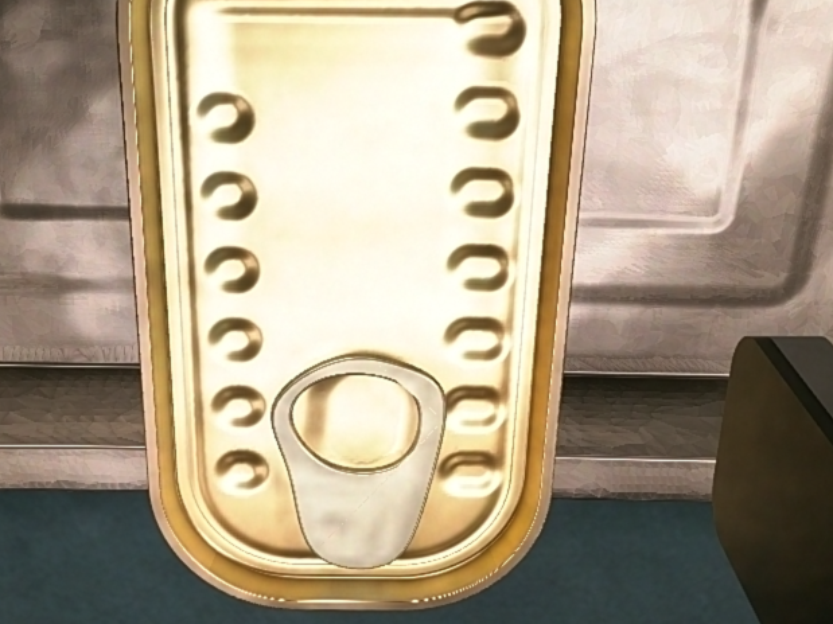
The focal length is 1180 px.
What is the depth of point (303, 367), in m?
0.155
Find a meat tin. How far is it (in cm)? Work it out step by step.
Pixel: (392, 194)
Endpoints: (133, 274), (572, 274)
Size in the image = 572 - 133 = 439 px
True size ≈ 5.4 cm
Depth = focal length × true size / size in the image = 1180 × 5.4 / 439 = 14.5 cm
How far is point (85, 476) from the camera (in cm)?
24.6
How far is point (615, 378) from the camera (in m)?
0.253
